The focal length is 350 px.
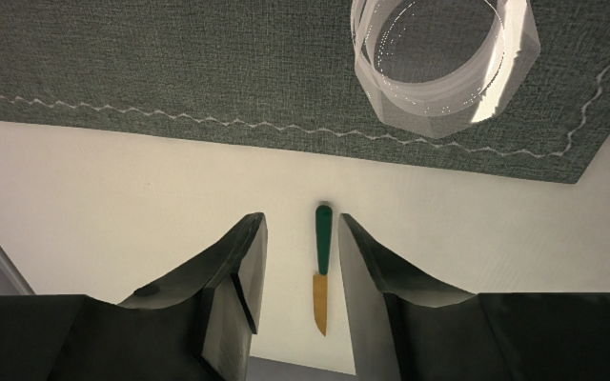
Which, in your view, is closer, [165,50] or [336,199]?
[165,50]

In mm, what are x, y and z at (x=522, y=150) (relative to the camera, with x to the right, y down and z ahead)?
(148, -27, 238)

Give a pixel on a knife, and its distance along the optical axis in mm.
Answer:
[322, 227], 302 mm

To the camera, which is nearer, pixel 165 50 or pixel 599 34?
pixel 599 34

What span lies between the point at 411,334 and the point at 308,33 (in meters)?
0.20

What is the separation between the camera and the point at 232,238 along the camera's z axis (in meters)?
0.12

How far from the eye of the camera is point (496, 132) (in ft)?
0.77

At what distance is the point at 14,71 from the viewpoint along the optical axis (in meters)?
0.28

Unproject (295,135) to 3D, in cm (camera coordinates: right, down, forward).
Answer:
(-0.7, -4.1, 26.4)

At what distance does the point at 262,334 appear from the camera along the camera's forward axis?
44.8 centimetres

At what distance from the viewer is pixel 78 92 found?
0.28m

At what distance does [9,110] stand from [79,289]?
260 mm

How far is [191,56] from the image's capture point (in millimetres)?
243

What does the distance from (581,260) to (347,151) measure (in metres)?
0.22

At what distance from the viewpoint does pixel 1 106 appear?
0.985 ft

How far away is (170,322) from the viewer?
60 mm

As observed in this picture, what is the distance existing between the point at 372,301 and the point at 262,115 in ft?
0.66

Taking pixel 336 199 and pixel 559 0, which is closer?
pixel 559 0
